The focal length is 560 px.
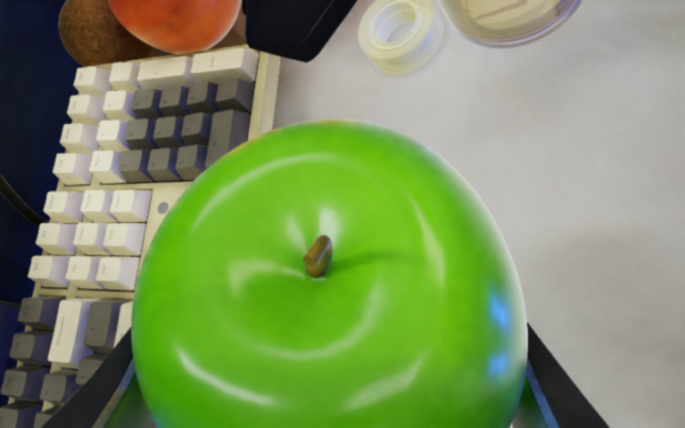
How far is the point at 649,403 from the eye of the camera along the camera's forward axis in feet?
0.714

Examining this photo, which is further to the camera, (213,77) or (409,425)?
(213,77)

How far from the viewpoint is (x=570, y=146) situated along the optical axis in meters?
0.263

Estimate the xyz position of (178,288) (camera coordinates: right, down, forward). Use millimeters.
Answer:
(-27, 12, 92)

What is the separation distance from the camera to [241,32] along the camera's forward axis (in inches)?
14.96

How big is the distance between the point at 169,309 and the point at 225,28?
27.6cm

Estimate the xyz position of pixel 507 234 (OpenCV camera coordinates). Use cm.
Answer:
(7.7, 0.9, 26.4)

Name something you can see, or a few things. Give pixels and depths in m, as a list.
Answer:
- transparent tape (411,55): 0.305 m

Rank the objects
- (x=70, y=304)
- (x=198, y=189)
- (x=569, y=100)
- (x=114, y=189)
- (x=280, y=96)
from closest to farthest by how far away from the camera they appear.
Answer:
(x=198, y=189) → (x=569, y=100) → (x=70, y=304) → (x=114, y=189) → (x=280, y=96)

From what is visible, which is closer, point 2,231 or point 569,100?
point 569,100

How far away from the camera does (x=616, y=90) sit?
261mm

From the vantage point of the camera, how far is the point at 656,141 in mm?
246

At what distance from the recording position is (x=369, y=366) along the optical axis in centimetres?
8.1

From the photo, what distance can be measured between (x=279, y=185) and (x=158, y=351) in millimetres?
34

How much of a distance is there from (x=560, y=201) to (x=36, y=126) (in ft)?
1.131

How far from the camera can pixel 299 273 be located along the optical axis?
0.316ft

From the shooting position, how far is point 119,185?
326 mm

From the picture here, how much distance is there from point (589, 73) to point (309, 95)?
0.160 m
